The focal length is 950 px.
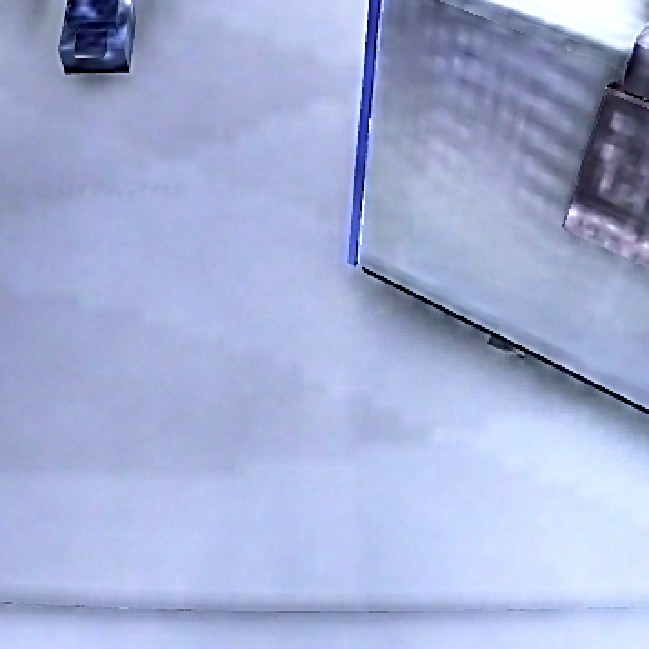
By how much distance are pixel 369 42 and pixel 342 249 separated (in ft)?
0.25

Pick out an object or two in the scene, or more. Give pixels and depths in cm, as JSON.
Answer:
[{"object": "small electronic component", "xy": [88, 19], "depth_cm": 28.0}]

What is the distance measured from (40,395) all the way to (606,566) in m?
0.13

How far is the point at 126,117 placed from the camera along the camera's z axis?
27.3 cm

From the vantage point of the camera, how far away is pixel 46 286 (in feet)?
0.78

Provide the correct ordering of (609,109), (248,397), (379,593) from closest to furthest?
(609,109), (379,593), (248,397)

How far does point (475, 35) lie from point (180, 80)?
0.14 meters

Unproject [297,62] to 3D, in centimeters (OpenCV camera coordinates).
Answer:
(-0.8, -7.9, 28.7)

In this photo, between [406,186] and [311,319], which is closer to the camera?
[406,186]

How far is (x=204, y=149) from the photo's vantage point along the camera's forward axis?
0.27 m

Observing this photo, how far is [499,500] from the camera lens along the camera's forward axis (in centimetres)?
20.2

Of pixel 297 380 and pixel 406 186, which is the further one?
pixel 297 380

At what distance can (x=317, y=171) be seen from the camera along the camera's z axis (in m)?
0.26

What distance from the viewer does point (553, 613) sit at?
18.9cm

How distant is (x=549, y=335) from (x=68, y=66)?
6.66 inches

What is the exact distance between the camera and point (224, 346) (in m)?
0.23

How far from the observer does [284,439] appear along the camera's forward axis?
0.692 feet

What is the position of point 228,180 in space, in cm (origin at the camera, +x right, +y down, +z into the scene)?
(-2.6, -3.9, 25.8)
